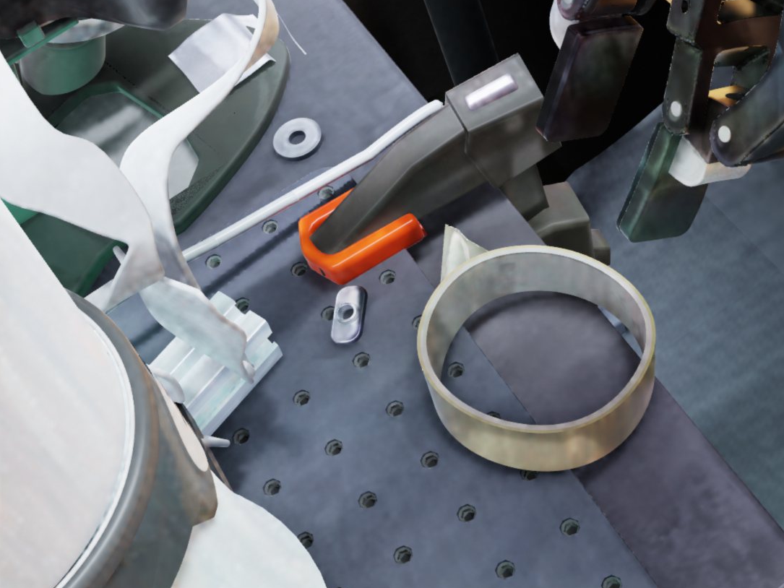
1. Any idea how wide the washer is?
Approximately 20 mm.
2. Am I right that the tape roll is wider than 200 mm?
no
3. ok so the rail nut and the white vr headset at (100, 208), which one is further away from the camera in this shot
It would be the rail nut.
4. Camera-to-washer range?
Close to 734 mm.
